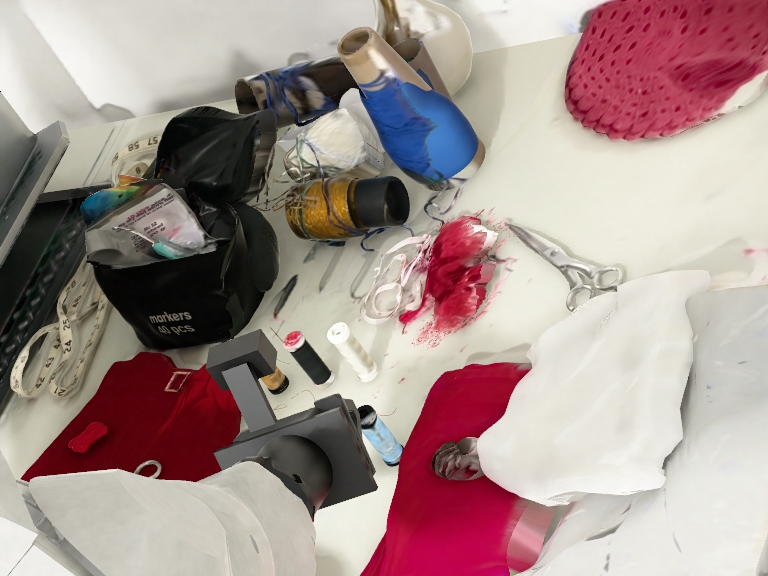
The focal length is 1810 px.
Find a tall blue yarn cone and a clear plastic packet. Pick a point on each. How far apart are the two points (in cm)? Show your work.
Tall blue yarn cone: at (407, 112), depth ≈ 159.2 cm
Clear plastic packet: at (154, 205), depth ≈ 165.6 cm
Gap across the image ≈ 24.3 cm
Depth gap = 165.6 - 159.2 = 6.4 cm
Total distance = √(gap across the image² + depth gap²) = √(24.3² + 6.4²) = 25.1 cm
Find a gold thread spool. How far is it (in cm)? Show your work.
Pixel: (351, 195)
Opposite edges: (329, 204), (409, 204)
Apparent size = 409 - 329 = 80 px
Actual size ≈ 7.4 cm
Distance from the camera = focal length · actual size / apparent size = 1810 · 7.4 / 80 = 167.4 cm
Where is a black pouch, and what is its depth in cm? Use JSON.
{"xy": [189, 152], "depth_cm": 171.6}
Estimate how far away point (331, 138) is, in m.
1.683
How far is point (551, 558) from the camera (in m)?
1.277
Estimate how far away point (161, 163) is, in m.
1.735
